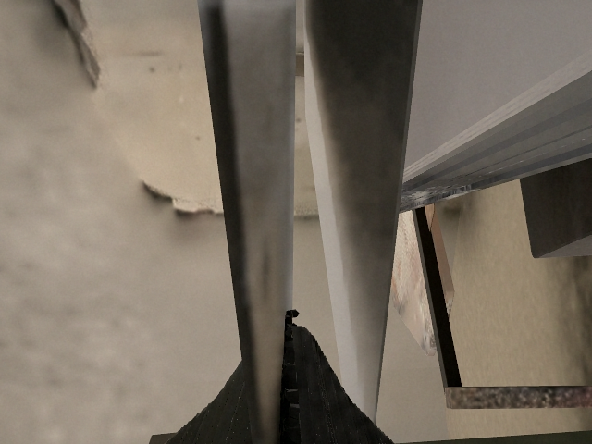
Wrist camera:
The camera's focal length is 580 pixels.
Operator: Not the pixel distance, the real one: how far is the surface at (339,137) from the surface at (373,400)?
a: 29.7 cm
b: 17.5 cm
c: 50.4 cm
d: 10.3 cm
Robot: d: 10.3 cm
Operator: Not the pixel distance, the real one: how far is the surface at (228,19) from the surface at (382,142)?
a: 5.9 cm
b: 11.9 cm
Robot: b: 11.9 cm
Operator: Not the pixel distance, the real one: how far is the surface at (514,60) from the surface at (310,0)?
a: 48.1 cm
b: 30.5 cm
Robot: b: 30.5 cm
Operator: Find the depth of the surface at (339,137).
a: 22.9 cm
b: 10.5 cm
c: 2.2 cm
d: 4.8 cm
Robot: a: 22.9 cm
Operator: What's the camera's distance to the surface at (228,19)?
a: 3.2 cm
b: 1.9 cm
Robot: b: 1.9 cm
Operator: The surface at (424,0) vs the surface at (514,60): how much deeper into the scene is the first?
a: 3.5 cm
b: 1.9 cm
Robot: a: 3.5 cm
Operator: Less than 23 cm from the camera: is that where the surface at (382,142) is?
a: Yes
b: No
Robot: a: Yes
